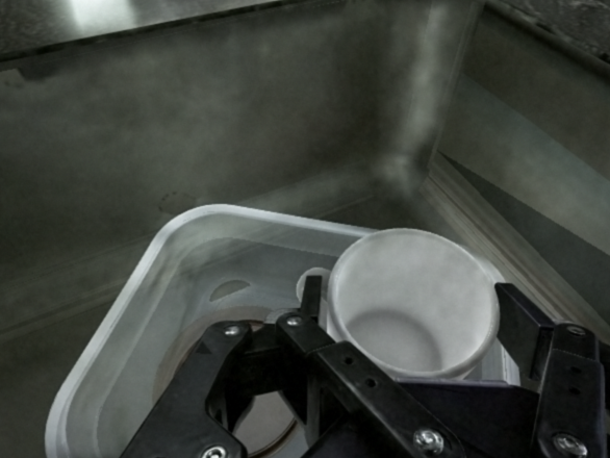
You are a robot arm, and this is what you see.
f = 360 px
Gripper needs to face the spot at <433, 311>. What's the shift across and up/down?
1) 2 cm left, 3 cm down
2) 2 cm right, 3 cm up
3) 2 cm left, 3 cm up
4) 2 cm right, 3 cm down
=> 4
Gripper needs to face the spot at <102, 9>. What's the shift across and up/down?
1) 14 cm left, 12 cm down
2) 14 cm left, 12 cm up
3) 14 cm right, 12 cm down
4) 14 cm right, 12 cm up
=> 2
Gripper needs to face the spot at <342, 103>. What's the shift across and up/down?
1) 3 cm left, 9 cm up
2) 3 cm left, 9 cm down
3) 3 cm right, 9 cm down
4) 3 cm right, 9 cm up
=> 1
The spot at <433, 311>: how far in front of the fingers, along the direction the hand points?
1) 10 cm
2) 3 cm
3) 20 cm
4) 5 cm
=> 2
